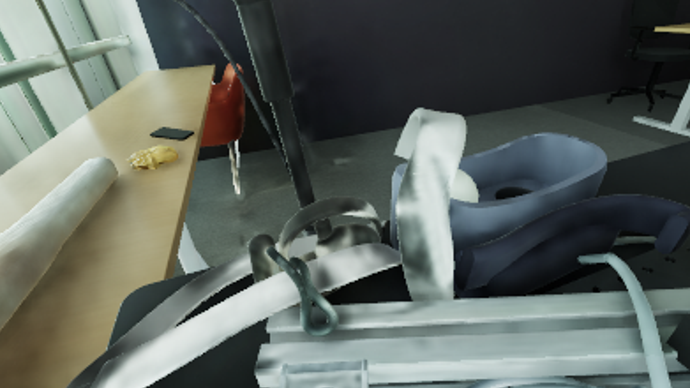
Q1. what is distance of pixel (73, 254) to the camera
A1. 54.8 centimetres

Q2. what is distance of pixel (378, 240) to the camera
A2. 22.8 centimetres

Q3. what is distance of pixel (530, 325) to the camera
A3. 17.0 centimetres

